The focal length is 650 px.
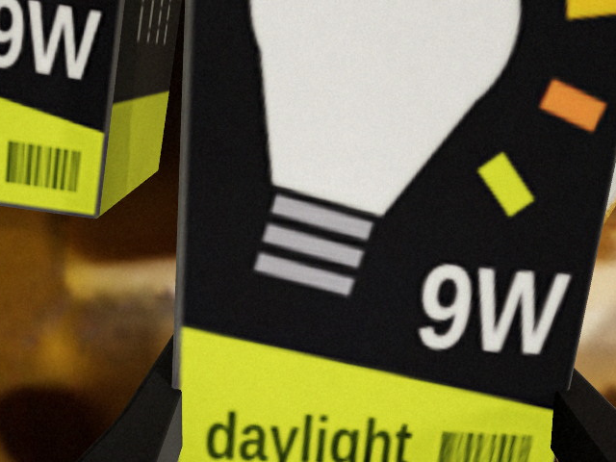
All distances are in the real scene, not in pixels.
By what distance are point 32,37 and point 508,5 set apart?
0.083 m

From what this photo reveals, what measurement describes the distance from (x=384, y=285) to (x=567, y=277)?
0.085ft

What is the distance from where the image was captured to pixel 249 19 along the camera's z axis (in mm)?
84

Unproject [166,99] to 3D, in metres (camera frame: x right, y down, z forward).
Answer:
(-0.038, -0.036, 0.174)

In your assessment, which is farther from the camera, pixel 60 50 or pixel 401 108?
pixel 60 50

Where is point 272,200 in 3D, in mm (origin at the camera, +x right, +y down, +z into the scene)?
(-5, -4, 89)

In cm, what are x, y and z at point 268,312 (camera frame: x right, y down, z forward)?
(-0.6, 1.2, 9.3)

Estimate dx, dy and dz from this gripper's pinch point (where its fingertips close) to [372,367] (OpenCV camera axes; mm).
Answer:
(1, 1, -31)

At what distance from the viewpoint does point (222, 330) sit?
94mm

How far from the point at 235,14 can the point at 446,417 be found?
6.5cm

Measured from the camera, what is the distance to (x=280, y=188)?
8.9 centimetres

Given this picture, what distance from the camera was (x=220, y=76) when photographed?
0.280 ft

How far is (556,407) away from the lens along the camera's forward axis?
96 mm

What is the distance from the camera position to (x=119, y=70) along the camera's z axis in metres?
0.122

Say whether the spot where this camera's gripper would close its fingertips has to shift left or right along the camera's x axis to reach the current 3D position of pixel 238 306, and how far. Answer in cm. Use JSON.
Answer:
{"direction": "left", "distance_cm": 1.8}

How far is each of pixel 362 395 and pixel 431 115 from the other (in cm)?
4.2

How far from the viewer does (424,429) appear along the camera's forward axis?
0.321 feet

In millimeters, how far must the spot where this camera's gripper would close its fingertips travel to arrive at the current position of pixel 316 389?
31

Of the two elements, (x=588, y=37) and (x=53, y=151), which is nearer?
(x=588, y=37)

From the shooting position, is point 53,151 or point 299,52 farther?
point 53,151

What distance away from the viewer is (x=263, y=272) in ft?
0.301

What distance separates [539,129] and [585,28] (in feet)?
0.045

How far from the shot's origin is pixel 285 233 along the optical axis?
9.0cm
